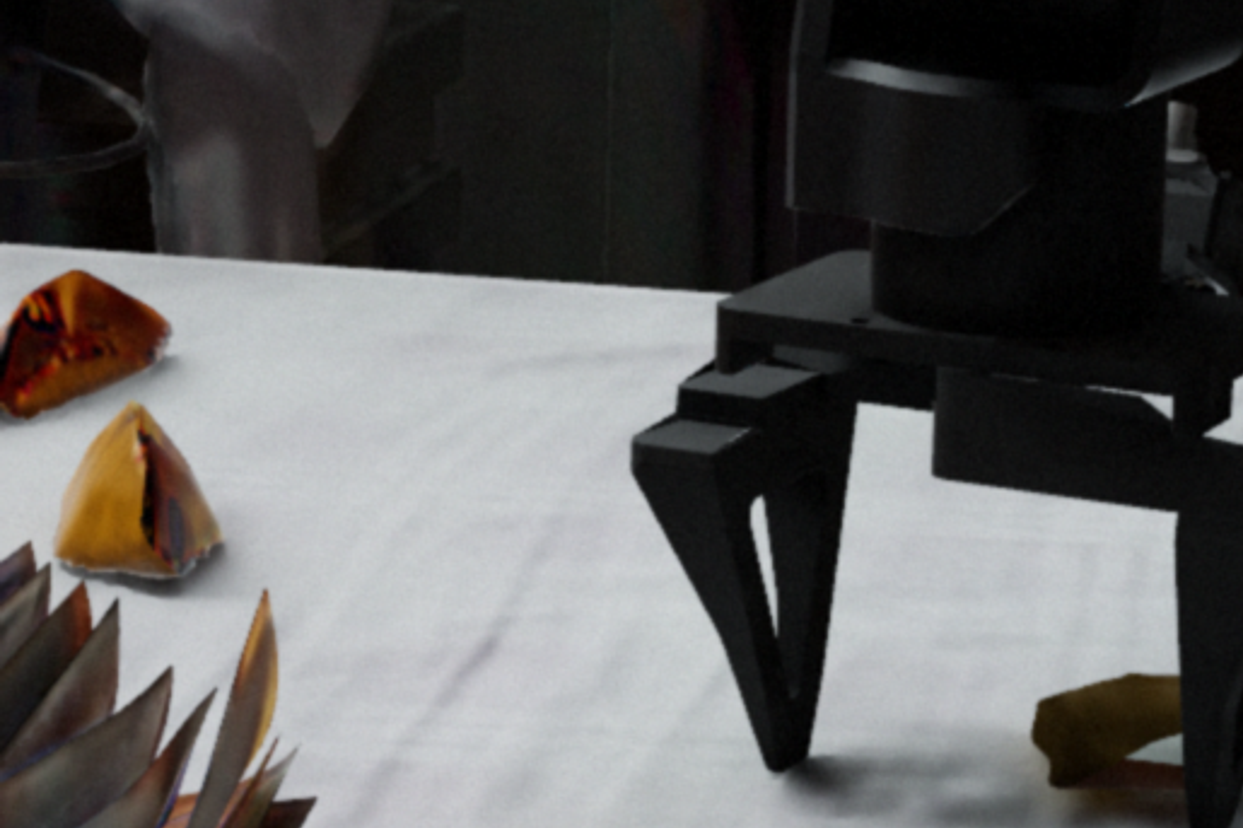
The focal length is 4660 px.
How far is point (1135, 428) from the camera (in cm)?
87.2
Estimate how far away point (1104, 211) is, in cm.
88.1
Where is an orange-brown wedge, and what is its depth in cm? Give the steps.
Pixel: (49, 339)
Opposite edges: (48, 281), (96, 390)
Size in the image = sqrt((96 - 48)**2 + (390 - 281)**2) = 119 px
True size ~ 3.2 cm
Depth = focal length * true size / size in the image = 4660 * 3.2 / 119 = 125.3 cm
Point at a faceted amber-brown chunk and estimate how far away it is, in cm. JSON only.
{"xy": [165, 512], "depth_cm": 106.3}
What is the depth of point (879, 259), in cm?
89.7
